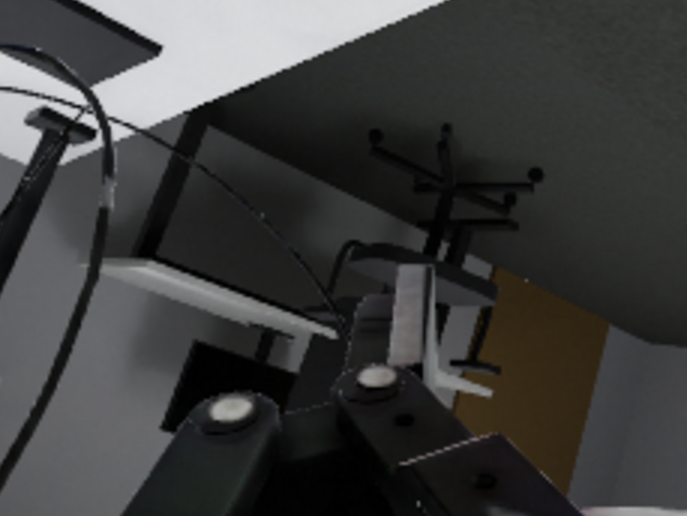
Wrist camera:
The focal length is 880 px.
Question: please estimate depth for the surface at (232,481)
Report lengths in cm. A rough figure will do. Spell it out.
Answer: Ten centimetres

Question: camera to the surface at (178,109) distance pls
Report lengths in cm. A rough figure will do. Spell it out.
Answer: Ninety-four centimetres

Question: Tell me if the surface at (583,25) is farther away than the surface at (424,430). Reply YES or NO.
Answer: YES

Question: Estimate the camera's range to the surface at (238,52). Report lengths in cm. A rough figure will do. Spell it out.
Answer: Seventy-two centimetres

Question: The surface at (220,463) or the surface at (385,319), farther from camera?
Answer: The surface at (385,319)

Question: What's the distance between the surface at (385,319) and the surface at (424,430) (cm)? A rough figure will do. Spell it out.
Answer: Four centimetres

